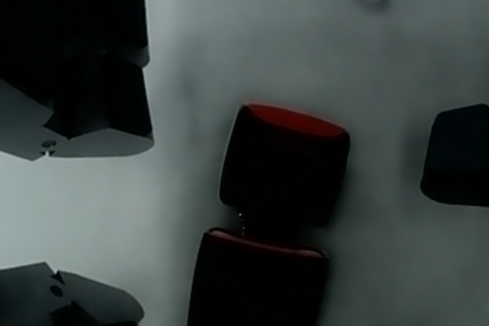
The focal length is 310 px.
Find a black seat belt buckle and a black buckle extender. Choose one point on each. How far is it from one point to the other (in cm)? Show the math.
Black seat belt buckle: at (271, 296), depth: about 11.0 cm
Black buckle extender: at (265, 189), depth: about 11.9 cm
Gap in the image plane: about 3.9 cm
Depth gap = 11.9 - 11.0 = 0.9 cm
Total distance = sqrt(gap in the image plane^2 + depth gap^2) = sqrt(3.9^2 + 0.9^2) = 4.0 cm
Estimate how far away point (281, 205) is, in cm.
12.1
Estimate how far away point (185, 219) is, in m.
0.142
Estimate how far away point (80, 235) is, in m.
0.136
